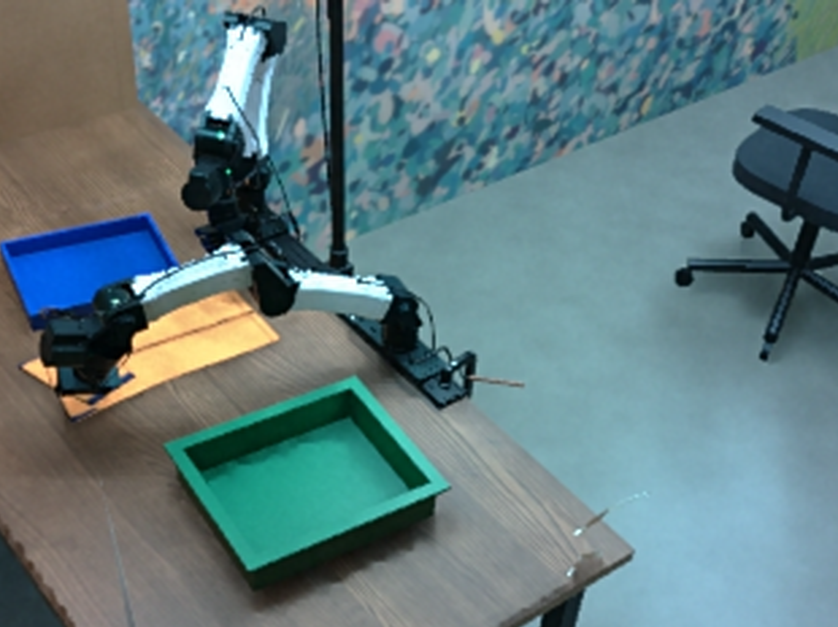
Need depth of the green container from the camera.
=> 2.14 metres.
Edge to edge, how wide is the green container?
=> 0.36 metres.
